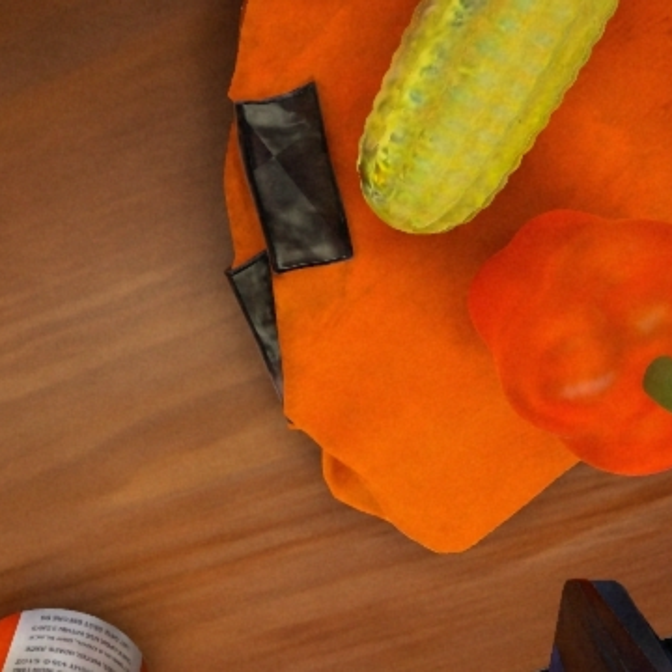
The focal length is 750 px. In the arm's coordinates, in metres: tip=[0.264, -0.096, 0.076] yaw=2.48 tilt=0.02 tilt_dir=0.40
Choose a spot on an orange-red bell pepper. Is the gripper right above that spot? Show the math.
Orange-red bell pepper: at (644, 387)
Going straight down, the gripper lands at: (237, 304)
Offset right in the image ≈ 0.071 m
Offset up in the image ≈ 0.017 m (measured parallel to the ground, though from here the point appears below the landing spot)
Image right, in the arm's axes = (cos(yaw), sin(yaw)) = (cos(2.48), sin(2.48)) = (-0.789, 0.614)
Image up, in the arm's axes = (-sin(yaw), cos(yaw)) = (-0.614, -0.789)
Move = offset right · image right + offset up · image up = 0.071 · (-0.789, 0.614) + 0.017 · (-0.614, -0.789) = (-0.066, 0.030) m
New position = tip + move = (0.264, -0.096) + (-0.066, 0.030) = (0.198, -0.066) m
Distance to move = √((-0.066)² + 0.030²) = 0.072 m
Lined up (within 0.02 m)? 0.072 ≥ 0.02, so no
